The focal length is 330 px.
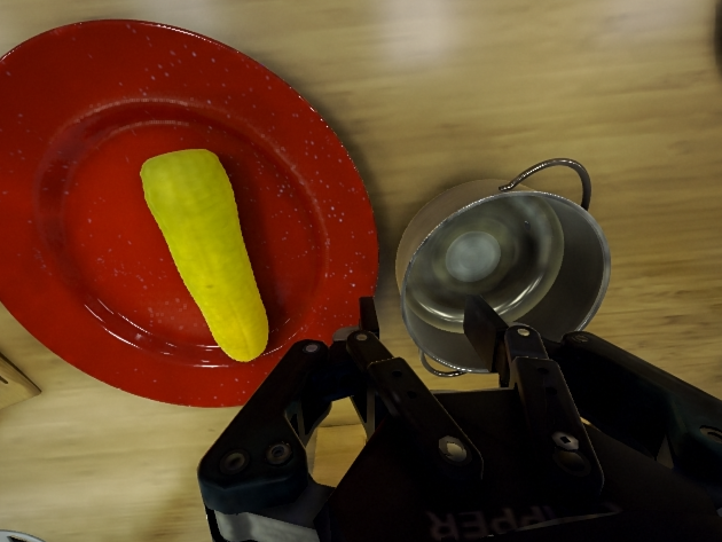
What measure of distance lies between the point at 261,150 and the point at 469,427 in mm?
184

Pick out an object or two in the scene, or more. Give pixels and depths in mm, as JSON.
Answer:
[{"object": "yellow corn", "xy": [193, 191], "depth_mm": 176}, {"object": "silver metal pot", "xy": [508, 253], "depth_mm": 241}]

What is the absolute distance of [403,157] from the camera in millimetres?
211

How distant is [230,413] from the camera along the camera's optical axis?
0.306 meters

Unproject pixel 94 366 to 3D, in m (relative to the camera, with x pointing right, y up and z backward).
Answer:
(-0.201, -0.072, -0.250)

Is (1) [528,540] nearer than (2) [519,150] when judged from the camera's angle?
Yes

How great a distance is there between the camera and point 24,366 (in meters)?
0.277

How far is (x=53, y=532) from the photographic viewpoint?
38.1 cm

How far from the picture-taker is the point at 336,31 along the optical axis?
0.182 meters

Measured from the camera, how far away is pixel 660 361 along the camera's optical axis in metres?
0.290

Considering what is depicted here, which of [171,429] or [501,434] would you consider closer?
[501,434]

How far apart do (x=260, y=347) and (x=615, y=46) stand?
0.949 feet

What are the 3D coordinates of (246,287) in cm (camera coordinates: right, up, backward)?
(-7.4, -1.0, -21.5)

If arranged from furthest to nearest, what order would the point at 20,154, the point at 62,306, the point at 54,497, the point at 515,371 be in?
1. the point at 54,497
2. the point at 62,306
3. the point at 20,154
4. the point at 515,371

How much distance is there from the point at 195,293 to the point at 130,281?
75mm

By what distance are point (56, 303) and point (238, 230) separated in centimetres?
14.7

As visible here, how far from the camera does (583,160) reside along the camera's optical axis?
215mm

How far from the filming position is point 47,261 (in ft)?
0.731
